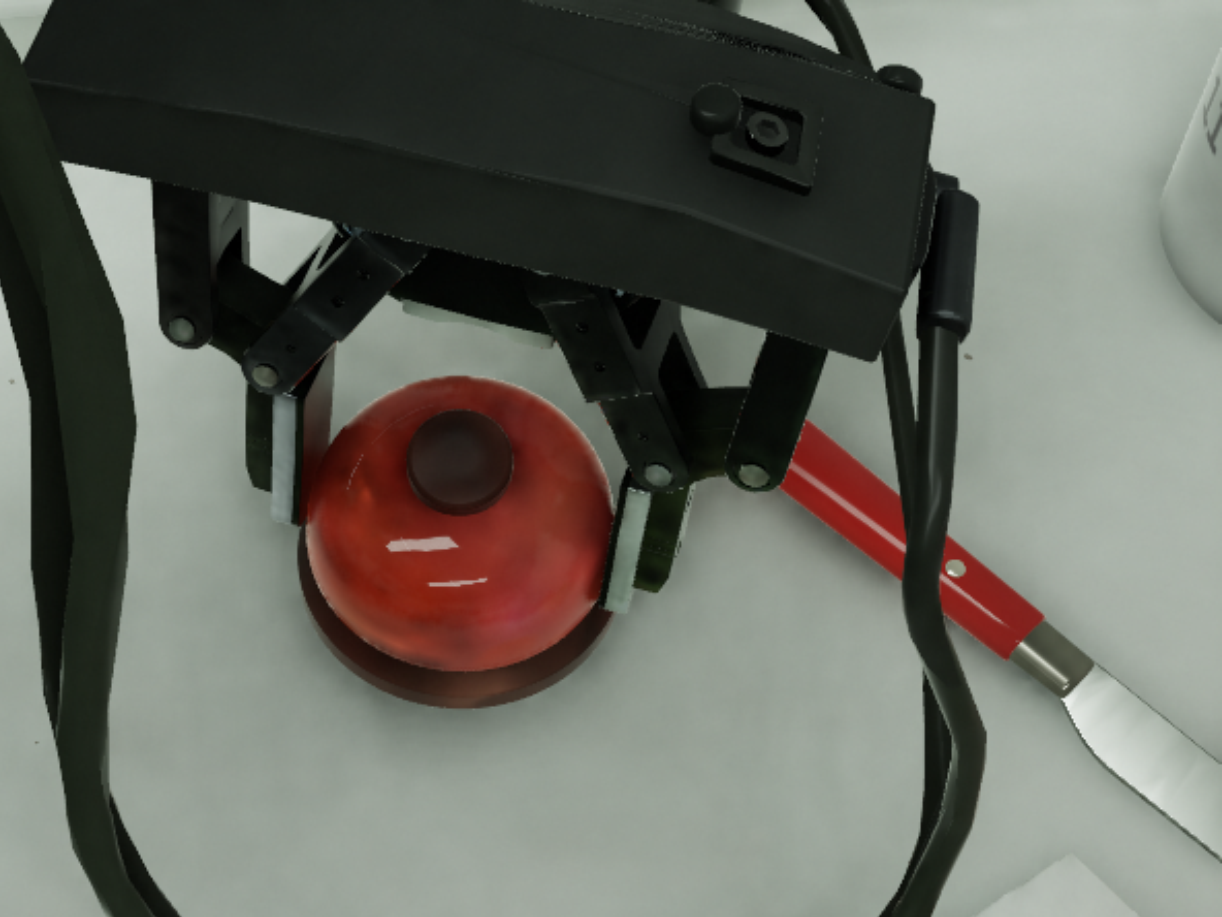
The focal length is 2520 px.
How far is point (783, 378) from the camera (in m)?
0.476
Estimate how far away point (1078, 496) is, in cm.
59.4
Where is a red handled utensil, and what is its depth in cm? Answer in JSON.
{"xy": [1154, 765], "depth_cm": 55.1}
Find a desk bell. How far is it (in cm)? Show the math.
Pixel: (407, 498)
Edges: (457, 375), (457, 708)
Span in pixels = 708 - 375 = 333 px
True span ≈ 7.0 cm
Depth = focal length × true span / span in pixels = 2520 × 7.0 / 333 = 53.0 cm
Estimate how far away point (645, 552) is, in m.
0.521
